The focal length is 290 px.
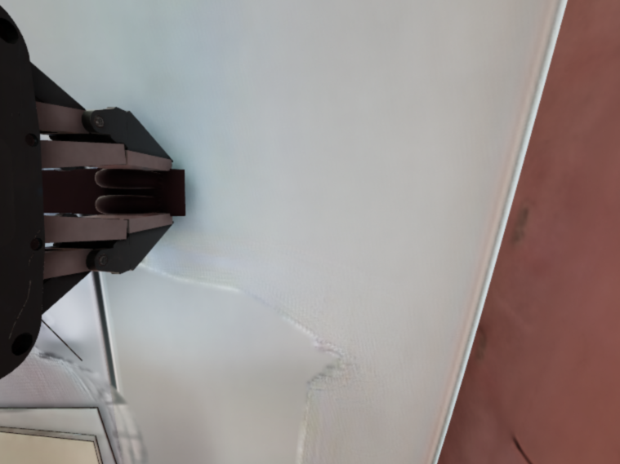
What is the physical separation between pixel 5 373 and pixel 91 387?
7.88 inches

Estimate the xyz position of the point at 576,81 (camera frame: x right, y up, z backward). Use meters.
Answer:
(0.294, 0.175, -0.336)

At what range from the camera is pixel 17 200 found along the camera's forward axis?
0.059 metres

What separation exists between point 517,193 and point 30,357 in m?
0.553

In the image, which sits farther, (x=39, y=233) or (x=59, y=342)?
(x=59, y=342)

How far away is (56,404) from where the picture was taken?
220 millimetres

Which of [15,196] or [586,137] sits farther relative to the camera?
[586,137]

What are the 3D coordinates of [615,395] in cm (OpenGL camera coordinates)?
(27.2, -14.3, -29.9)

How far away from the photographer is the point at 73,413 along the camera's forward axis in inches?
8.62

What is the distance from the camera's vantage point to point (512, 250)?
43.1cm

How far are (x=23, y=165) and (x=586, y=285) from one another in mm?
438

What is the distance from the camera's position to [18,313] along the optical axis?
62 mm

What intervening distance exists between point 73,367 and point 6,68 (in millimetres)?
228

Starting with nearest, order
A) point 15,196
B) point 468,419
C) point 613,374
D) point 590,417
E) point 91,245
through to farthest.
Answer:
point 15,196
point 91,245
point 613,374
point 590,417
point 468,419

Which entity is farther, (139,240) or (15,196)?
(139,240)

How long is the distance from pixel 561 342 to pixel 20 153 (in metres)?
0.467

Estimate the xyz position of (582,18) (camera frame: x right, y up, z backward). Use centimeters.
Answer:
(30.0, 24.5, -32.9)

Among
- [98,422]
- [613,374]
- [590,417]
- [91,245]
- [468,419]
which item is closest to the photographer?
[91,245]

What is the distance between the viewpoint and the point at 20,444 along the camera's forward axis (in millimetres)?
226

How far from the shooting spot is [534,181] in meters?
0.393

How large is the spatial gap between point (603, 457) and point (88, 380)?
45.3 cm

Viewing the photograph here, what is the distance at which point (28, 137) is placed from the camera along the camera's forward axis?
0.199ft

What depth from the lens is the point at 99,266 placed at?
0.103 m
